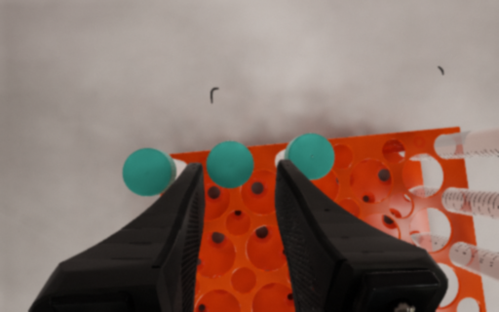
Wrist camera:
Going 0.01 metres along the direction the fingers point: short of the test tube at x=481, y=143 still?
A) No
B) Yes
B
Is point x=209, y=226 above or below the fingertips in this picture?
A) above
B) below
B
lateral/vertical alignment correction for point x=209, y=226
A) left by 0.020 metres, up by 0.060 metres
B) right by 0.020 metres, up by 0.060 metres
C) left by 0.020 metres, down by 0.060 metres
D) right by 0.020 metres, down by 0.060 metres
C
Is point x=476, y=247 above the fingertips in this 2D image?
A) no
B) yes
A
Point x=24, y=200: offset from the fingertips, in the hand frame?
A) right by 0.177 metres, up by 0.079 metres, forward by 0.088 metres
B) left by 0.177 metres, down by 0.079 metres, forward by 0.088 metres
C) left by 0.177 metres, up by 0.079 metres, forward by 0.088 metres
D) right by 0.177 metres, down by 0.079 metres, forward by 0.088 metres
B
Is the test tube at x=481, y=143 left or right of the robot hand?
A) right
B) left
A
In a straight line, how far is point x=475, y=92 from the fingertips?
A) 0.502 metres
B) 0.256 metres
B
